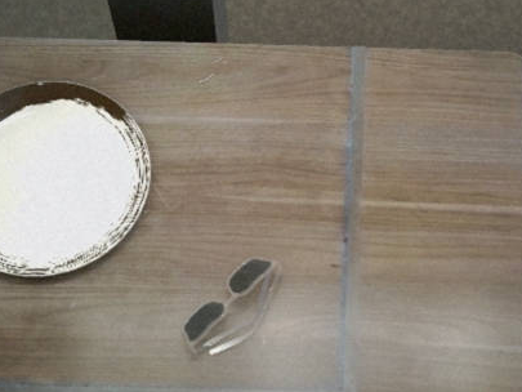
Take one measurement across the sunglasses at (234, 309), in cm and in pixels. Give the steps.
Real size ~ 14.3 cm
Opposite edges: (193, 351), (280, 264)
Size in pixels = sqrt((280 - 193)**2 + (351 - 264)**2) = 123 px
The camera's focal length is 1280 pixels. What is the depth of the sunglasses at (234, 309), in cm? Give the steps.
Distance = focal length * real size / size in pixels = 1280 * 14.3 / 123 = 148.8 cm
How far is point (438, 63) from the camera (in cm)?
162.5
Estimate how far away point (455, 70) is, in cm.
162.0
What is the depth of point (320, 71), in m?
1.624
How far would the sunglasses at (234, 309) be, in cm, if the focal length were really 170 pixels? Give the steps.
Distance = focal length * real size / size in pixels = 170 * 14.3 / 123 = 19.8 cm
